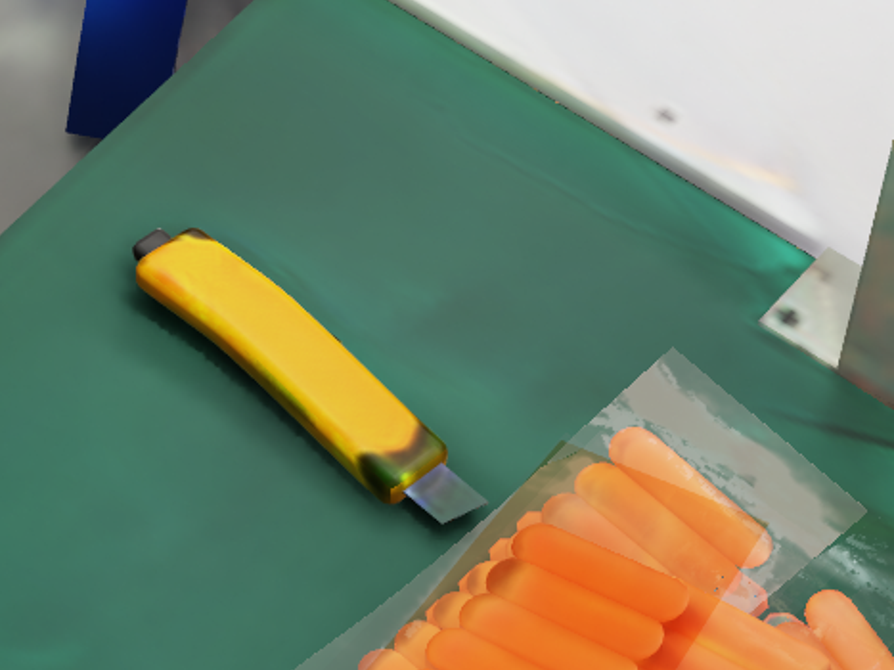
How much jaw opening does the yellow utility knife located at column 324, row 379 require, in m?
0.03 meters
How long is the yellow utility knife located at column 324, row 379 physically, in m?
0.15 meters
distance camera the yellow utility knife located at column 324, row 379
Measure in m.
1.21 meters
